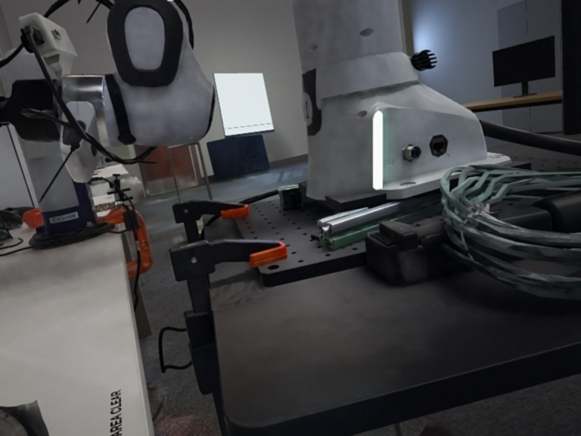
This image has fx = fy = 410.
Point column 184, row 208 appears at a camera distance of 57.4 cm.
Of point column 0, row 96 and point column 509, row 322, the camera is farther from point column 0, row 96.
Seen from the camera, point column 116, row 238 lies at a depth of 70.7 cm.
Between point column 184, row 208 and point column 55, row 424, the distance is 36.5 cm.
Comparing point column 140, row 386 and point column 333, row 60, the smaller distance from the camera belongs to point column 140, row 386.
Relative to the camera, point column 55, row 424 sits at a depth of 23.5 cm.
